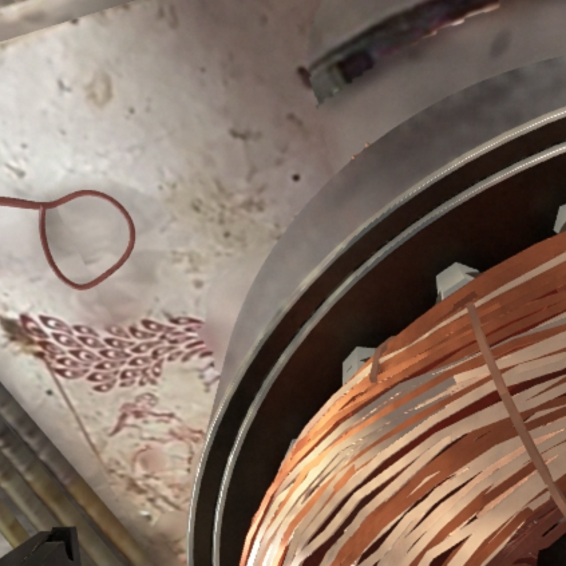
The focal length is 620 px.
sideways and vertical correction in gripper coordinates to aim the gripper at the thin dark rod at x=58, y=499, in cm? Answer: You'd move 5.8cm to the left and 2.8cm down.
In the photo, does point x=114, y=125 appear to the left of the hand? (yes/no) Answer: yes
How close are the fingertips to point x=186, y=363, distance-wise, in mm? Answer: Around 55mm to point x=186, y=363.
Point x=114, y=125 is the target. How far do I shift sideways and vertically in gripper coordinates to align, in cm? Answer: Go 3.6cm to the left and 5.7cm up.
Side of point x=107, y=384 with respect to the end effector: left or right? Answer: Easy: left.
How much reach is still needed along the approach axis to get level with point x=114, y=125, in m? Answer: 0.046m along the approach axis.
